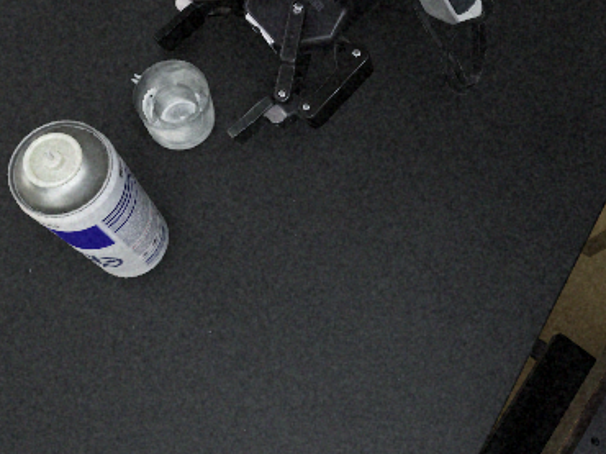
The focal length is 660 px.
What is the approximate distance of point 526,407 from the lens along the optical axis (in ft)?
3.715

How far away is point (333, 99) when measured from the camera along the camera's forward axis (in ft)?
1.356

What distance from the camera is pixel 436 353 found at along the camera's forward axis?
504 millimetres

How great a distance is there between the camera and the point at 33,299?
0.514m

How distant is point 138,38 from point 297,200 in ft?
0.687

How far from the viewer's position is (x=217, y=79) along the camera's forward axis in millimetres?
563

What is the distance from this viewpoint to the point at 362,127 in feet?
1.808

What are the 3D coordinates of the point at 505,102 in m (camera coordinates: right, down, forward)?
(0.175, -0.108, 0.557)

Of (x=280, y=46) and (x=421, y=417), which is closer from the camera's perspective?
(x=280, y=46)

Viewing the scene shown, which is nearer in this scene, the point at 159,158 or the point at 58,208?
the point at 58,208

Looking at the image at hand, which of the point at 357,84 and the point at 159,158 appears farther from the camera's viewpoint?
the point at 159,158

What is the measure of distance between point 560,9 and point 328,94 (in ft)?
0.991

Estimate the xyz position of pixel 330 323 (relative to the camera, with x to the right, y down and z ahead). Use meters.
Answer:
(0.020, 0.071, 0.509)

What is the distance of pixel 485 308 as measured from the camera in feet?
1.682

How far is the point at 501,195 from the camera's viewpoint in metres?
0.536

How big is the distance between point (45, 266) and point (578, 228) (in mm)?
423

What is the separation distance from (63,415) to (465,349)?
298 millimetres
